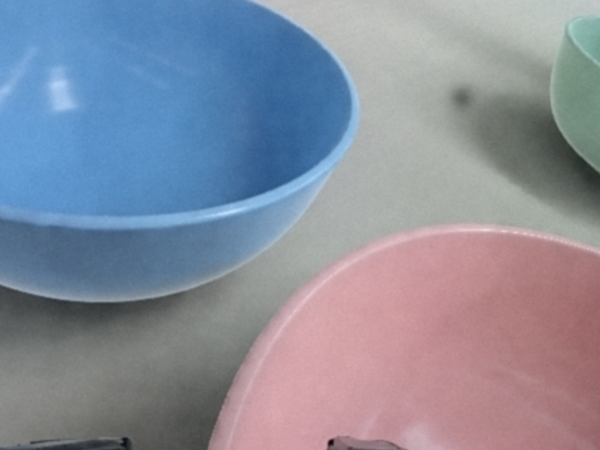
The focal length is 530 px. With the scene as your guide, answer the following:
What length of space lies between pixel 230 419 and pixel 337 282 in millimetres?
34

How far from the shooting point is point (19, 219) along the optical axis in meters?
0.093

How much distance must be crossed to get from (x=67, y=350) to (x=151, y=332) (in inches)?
0.83

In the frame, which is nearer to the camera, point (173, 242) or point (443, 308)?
point (173, 242)

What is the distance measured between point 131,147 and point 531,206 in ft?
0.561

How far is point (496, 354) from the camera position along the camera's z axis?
5.38 inches

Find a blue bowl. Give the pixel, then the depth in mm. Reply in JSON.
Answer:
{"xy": [126, 173], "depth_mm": 184}

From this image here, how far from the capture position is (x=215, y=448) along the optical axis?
0.073 metres

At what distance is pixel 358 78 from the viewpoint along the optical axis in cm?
28.6

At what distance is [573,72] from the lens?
234mm

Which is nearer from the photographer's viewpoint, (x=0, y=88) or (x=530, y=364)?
(x=530, y=364)

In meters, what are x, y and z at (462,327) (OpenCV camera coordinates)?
(0.040, 0.025, 0.133)

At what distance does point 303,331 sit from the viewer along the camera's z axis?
9.7 cm

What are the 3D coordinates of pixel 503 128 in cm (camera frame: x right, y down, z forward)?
(11.1, -5.3, 28.1)

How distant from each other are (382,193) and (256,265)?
69 millimetres

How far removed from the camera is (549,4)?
490mm

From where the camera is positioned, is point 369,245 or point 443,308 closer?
point 369,245

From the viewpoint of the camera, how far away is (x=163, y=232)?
10.1cm
